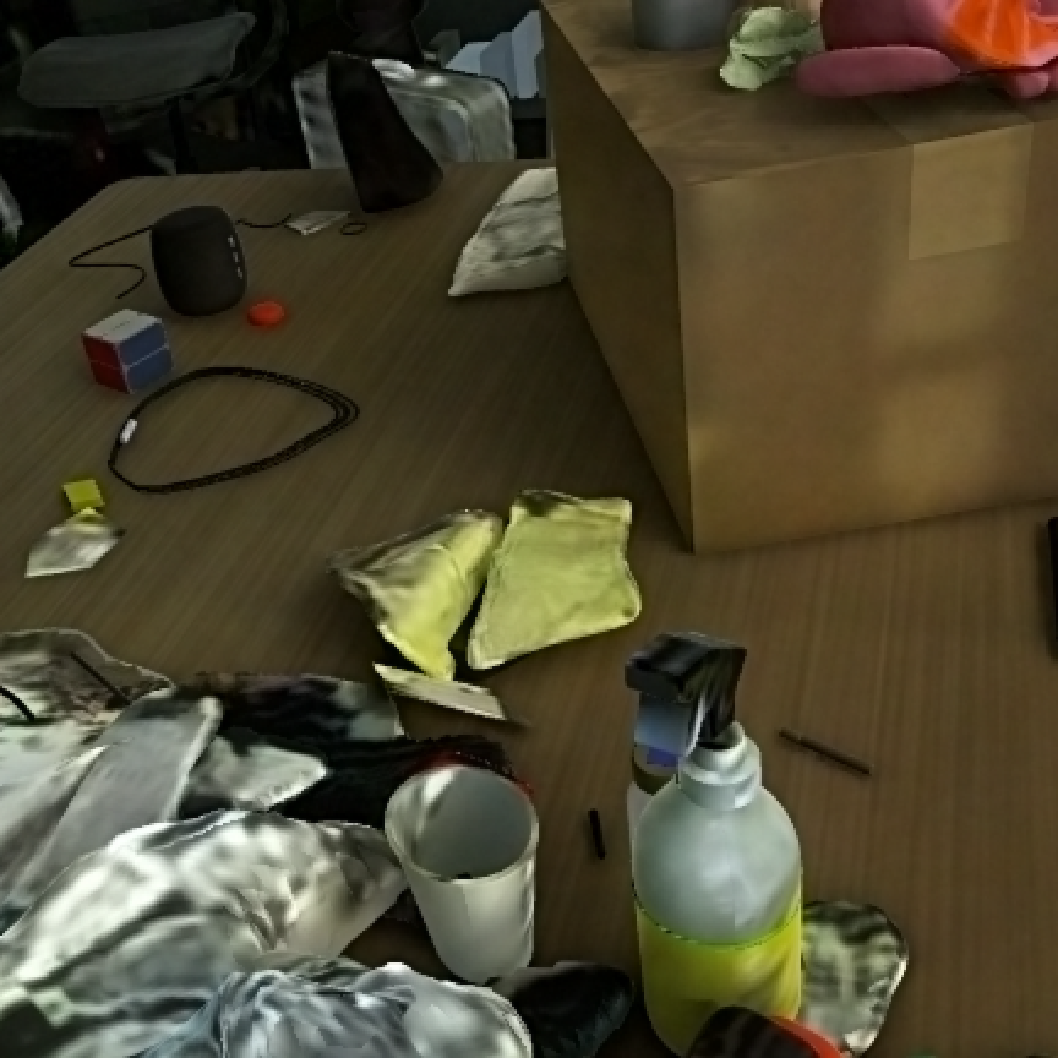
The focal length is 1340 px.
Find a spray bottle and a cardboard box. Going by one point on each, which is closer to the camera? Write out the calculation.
Spray bottle: pixel (748, 936), depth ≈ 54.0 cm
Cardboard box: pixel (787, 380), depth ≈ 82.7 cm
Compare the depths: 54.0 < 82.7
Answer: spray bottle
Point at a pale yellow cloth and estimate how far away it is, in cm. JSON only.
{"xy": [547, 593], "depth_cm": 82.8}
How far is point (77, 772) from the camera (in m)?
0.727
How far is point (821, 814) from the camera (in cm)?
70.1
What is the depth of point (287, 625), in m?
0.916
